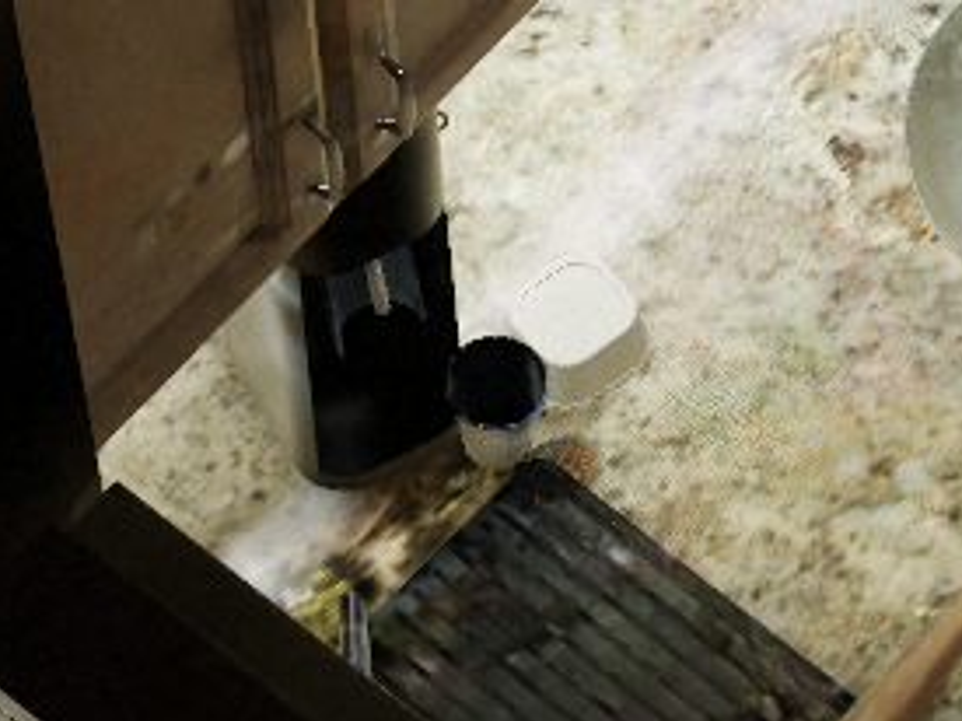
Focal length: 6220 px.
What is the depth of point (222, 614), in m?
2.81
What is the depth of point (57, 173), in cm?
315.7
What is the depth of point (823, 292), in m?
4.01
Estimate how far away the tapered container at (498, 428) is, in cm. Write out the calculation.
Actual size: about 6.1 cm
Edge pixels: (448, 402), (545, 402)
Apparent size = 545 - 448 = 97 px
Distance from the camera = focal length * actual size / apparent size = 6220 * 6.1 / 97 = 391.2 cm
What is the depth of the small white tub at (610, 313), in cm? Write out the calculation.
Actual size: about 8.5 cm
Edge pixels: (538, 276), (613, 384)
Apparent size = sqrt((613 - 538)^2 + (384 - 276)^2) = 131 px
Distance from the camera = focal length * actual size / apparent size = 6220 * 8.5 / 131 = 403.6 cm
